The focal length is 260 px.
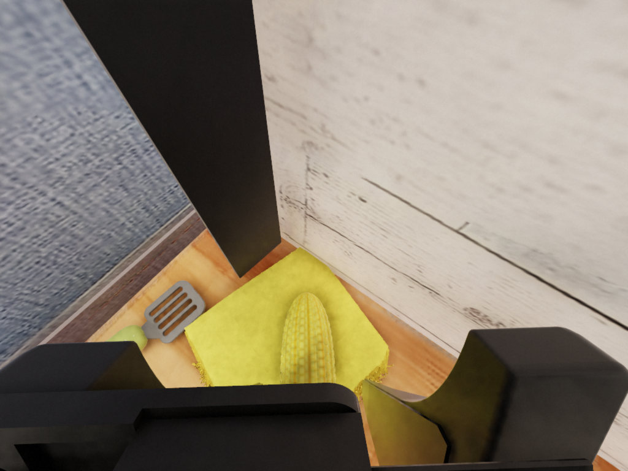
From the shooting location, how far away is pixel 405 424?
0.268 ft

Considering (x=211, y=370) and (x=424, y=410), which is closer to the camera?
(x=424, y=410)

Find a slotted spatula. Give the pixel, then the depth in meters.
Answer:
[150,328], 0.183 meters

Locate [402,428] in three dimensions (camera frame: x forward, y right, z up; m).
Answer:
(0.085, 0.028, -0.062)

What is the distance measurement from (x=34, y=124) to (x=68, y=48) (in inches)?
1.47

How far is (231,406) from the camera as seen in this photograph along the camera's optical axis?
35mm

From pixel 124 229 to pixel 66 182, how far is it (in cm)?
5.4

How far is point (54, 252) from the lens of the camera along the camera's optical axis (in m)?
0.160

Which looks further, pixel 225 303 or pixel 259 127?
pixel 225 303

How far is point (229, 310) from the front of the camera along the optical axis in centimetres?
18.9

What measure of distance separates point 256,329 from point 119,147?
142 millimetres

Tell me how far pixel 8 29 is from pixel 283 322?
0.189 meters

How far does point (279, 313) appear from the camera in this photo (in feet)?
0.619

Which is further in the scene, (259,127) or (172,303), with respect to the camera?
(172,303)

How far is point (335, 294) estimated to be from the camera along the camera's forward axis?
0.197 meters

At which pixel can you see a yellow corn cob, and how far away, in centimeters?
[302, 346], 15.4 centimeters

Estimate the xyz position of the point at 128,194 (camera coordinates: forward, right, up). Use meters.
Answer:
(0.179, -0.126, 0.028)

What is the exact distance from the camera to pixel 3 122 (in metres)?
0.112

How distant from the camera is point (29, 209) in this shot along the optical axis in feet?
0.450
